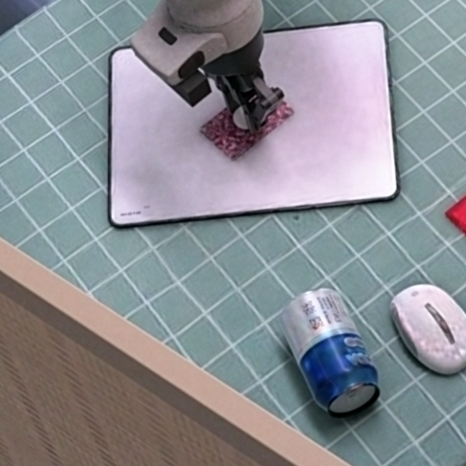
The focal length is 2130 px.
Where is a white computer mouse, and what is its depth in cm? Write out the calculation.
Pixel: (431, 306)
Edge pixels: (408, 287), (461, 368)
Size in pixels = √((461 − 408)² + (368 − 287)²) = 97 px
Actual size ≈ 9.5 cm
Depth = focal length × actual size / size in pixels = 2130 × 9.5 / 97 = 208.6 cm
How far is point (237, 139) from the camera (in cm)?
220.9
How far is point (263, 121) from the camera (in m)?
2.150
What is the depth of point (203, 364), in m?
2.078
